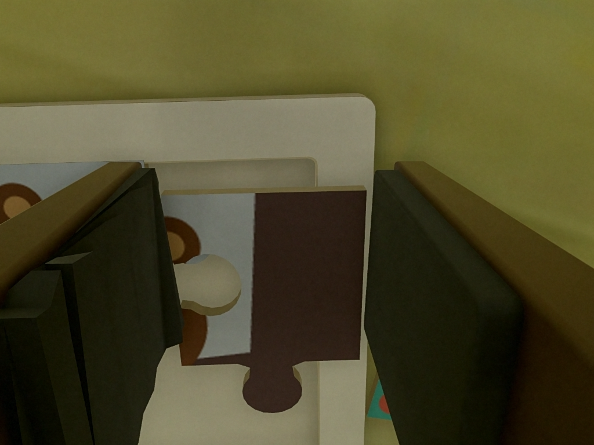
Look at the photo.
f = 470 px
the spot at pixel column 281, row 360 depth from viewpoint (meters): 0.076
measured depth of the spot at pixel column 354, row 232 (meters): 0.069
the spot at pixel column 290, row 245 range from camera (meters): 0.069
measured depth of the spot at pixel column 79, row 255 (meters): 0.037
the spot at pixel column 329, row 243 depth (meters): 0.069
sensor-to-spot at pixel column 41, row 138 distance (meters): 0.076
